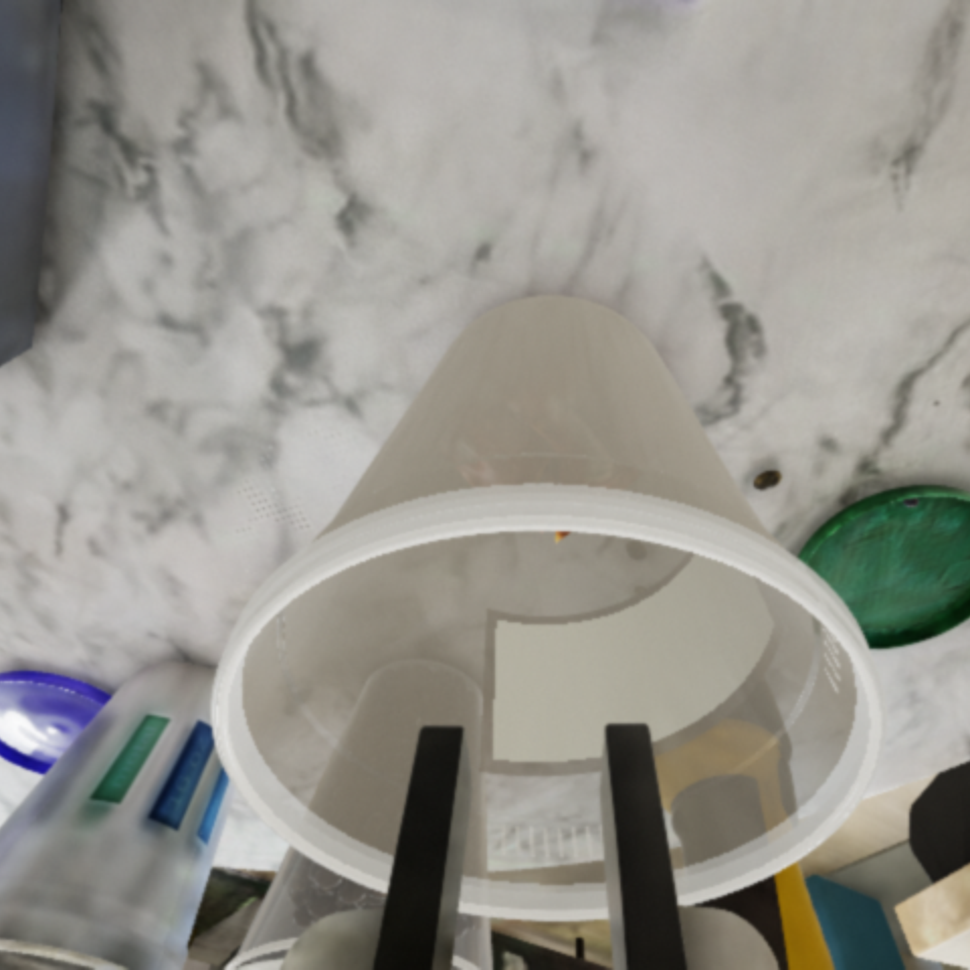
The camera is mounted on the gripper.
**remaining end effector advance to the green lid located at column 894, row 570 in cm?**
13.4 cm

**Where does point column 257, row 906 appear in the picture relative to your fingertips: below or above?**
below

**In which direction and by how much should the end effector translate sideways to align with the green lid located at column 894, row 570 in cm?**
14.7 cm to the right

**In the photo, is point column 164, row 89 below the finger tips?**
no

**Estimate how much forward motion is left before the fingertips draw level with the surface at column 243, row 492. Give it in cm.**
13.9 cm

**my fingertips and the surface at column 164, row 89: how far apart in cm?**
19.7 cm

